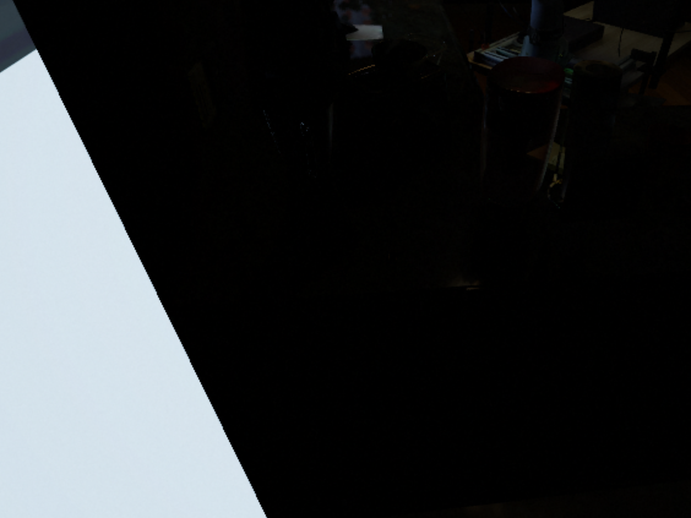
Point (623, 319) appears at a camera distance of eighty-three centimetres.
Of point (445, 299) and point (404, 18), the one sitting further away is point (404, 18).
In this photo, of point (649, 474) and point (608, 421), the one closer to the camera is point (608, 421).
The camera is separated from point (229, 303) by eighty-one centimetres.
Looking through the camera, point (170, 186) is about eighty-one centimetres away.
